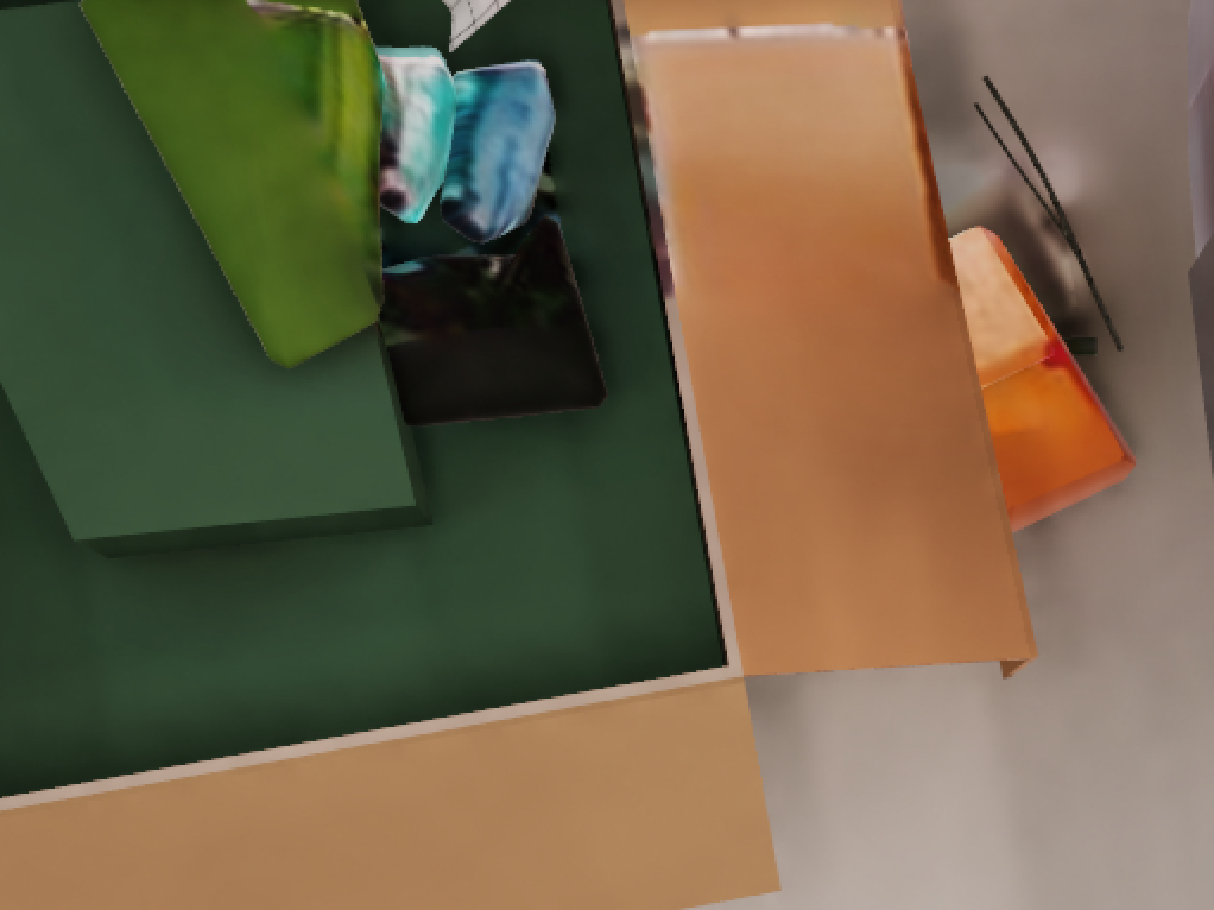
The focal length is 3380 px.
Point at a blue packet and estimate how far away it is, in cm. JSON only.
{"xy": [485, 150], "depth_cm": 169.3}
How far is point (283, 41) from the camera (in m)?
1.64
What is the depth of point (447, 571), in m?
1.73
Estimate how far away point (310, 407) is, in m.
1.65
